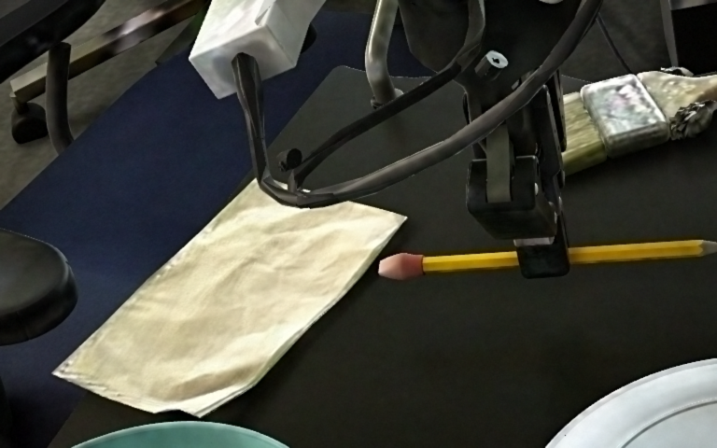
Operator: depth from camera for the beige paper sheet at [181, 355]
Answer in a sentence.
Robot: From where the picture was taken, the beige paper sheet at [181, 355] is about 79.2 centimeters away.
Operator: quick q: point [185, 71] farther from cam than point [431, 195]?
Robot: Yep.
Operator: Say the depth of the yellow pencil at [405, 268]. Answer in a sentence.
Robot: The camera sees the yellow pencil at [405, 268] at a depth of 75.3 centimeters.
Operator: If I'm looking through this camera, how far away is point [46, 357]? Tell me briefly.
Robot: Point [46, 357] sits 119.3 centimeters from the camera.
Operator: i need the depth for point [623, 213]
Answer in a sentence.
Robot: Relative to the camera, point [623, 213] sits at a depth of 80.0 centimeters.
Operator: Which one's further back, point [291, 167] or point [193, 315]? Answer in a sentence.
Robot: Between point [193, 315] and point [291, 167], the one that lies farther from the camera is point [193, 315].
